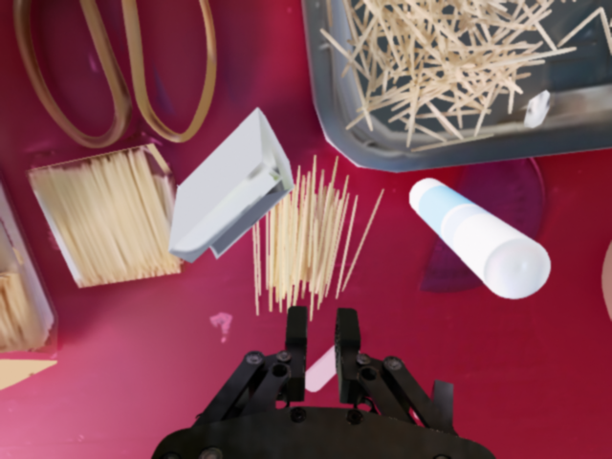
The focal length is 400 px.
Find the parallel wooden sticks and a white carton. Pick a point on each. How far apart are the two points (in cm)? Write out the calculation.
Parallel wooden sticks: pixel (122, 207), depth ~ 21.9 cm
White carton: pixel (227, 172), depth ~ 11.8 cm
Difference in the image plane ~ 7.7 cm
Depth difference = 21.9 - 11.8 = 10.1 cm
Straight-line distance = sqrt(difference in the image plane**2 + depth difference**2) = sqrt(7.7**2 + 10.1**2) = 12.7 cm
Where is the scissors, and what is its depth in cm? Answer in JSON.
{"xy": [118, 132], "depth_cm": 21.0}
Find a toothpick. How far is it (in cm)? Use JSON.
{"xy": [484, 22], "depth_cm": 19.0}
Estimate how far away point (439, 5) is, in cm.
19.2
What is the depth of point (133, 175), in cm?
21.4
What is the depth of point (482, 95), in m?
0.207
